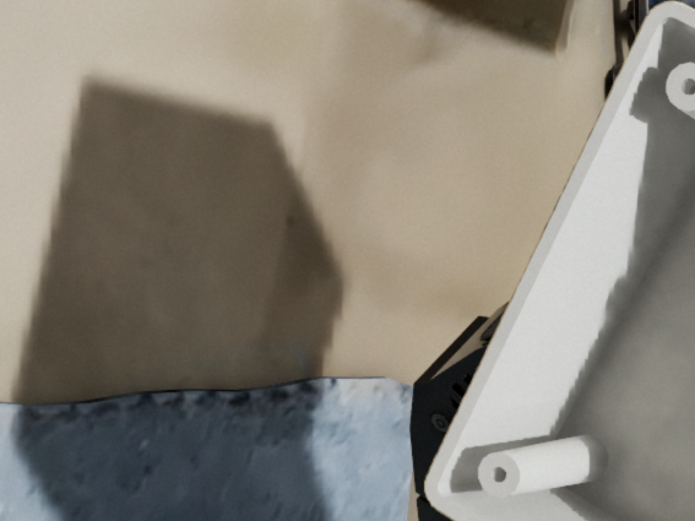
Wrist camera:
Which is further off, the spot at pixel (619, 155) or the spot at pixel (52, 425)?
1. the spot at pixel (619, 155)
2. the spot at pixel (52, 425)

2. the spot at pixel (52, 425)

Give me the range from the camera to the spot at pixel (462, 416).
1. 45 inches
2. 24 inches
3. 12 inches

3. 12 inches

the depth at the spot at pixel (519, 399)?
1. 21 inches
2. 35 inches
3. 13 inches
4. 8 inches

3. 13 inches

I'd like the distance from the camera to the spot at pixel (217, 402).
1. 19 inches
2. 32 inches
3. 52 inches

1. 19 inches

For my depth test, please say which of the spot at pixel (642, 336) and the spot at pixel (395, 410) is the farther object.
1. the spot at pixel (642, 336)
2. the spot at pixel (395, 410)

2. the spot at pixel (395, 410)

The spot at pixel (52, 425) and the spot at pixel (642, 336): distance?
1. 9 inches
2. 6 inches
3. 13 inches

2. 6 inches

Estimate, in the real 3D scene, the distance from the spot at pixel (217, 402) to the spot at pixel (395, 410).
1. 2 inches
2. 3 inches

2. 3 inches

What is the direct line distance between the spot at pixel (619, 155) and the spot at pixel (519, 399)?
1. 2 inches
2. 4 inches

1. 2 inches

